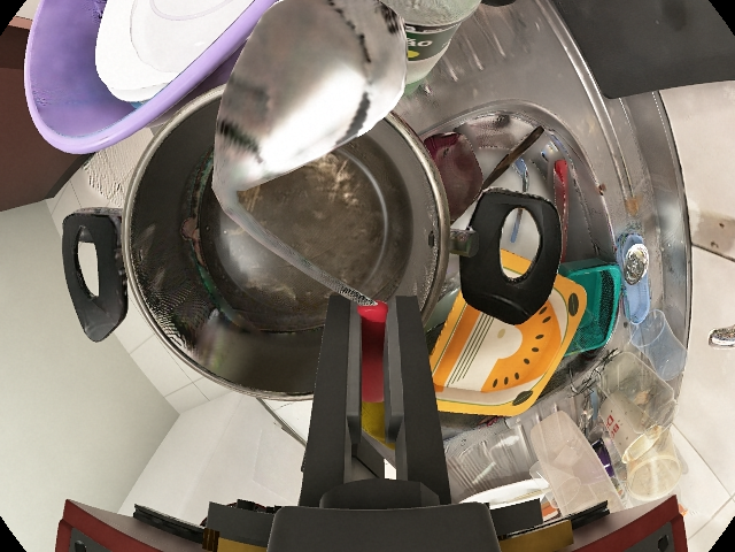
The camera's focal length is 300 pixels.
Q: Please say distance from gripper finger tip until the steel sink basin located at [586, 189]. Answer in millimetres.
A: about 366 millimeters
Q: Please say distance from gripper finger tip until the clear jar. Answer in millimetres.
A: about 430 millimeters
